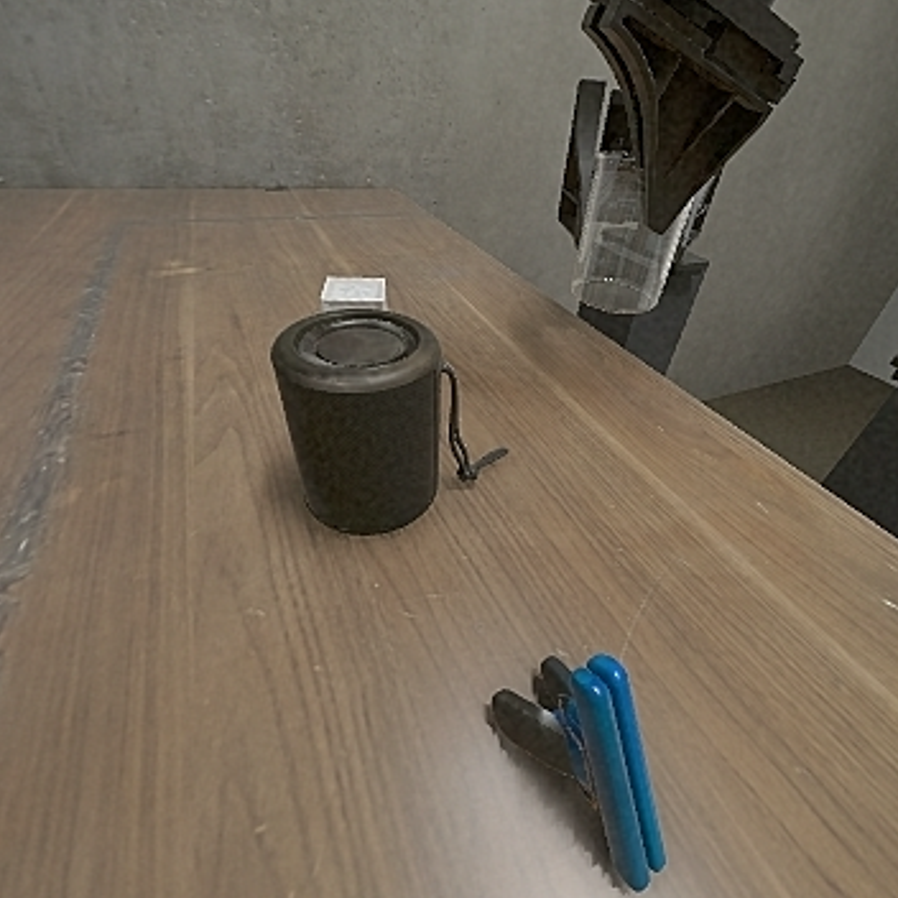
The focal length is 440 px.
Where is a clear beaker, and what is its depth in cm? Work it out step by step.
Location: (633, 284)
Edges: (584, 225), (678, 243)
Apparent span = √((678 - 584)² + (243 - 225)²) = 96 px
Real span ≈ 6.6 cm
Depth = focal length · real span / apparent span = 440 · 6.6 / 96 = 30.2 cm
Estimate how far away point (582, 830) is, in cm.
15.7
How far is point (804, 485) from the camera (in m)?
0.314
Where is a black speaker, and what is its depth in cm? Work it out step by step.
Location: (371, 480)
Edges: (306, 316), (427, 509)
Apparent span = √((427 - 306)² + (509 - 316)²) = 228 px
Real span ≈ 12.2 cm
Depth = focal length · real span / apparent span = 440 · 12.2 / 228 = 23.5 cm
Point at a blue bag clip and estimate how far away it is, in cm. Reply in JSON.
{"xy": [608, 758], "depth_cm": 13.1}
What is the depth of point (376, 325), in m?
0.232
